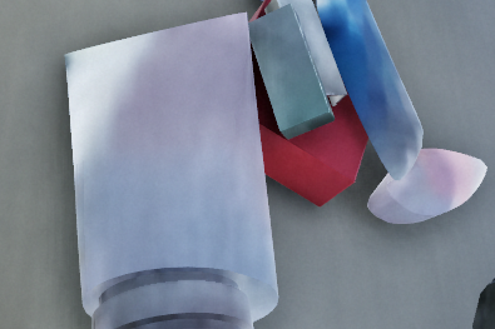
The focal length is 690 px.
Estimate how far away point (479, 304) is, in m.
0.104
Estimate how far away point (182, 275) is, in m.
0.122
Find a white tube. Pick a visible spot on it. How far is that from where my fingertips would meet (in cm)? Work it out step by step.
Where the fingertips would meet: at (204, 268), depth ≈ 10.2 cm
White tube: at (194, 114), depth ≈ 14.3 cm
Ahead = object depth − fingertip depth = 14.3 − 10.2 = 4.1 cm
Right of the fingertips ≈ 0.0 cm
Down from the fingertips ≈ -2.6 cm
Total distance = √(ahead² + right² + down²) = √(4.1² + 0.0² + (-2.6)²) = 4.9 cm
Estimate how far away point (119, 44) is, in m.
0.171
